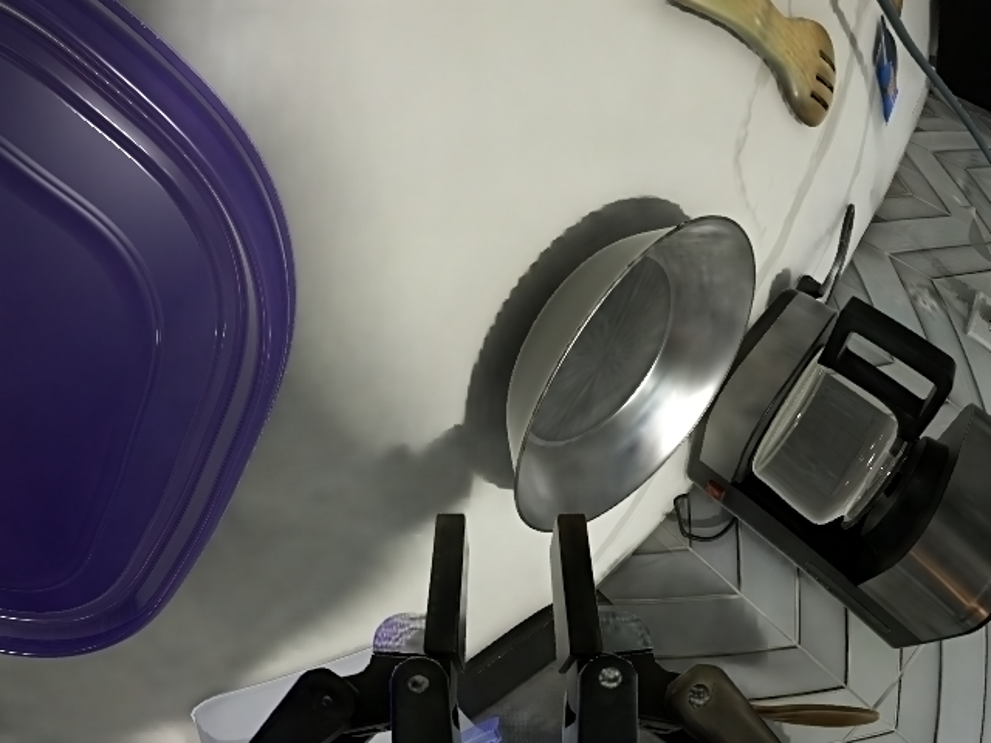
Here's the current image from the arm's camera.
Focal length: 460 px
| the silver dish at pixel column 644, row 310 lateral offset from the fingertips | Right by 5.6 centimetres. |
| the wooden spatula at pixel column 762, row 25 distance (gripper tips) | 19.6 centimetres. |
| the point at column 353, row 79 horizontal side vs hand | Left. |
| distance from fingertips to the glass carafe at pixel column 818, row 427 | 23.2 centimetres. |
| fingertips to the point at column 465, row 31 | 12.1 centimetres. |
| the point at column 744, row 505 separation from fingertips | 27.1 centimetres. |
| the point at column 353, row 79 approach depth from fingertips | 2.9 centimetres. |
